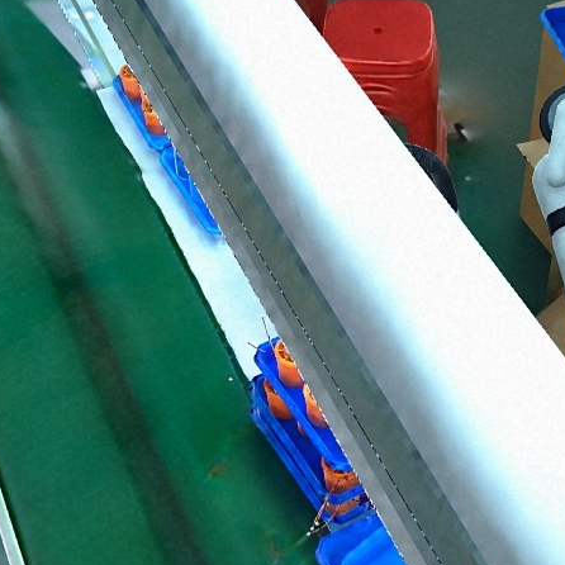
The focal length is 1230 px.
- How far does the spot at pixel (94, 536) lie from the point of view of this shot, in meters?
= 1.73
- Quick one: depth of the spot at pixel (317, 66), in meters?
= 1.08
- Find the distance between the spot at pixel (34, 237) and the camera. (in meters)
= 2.16
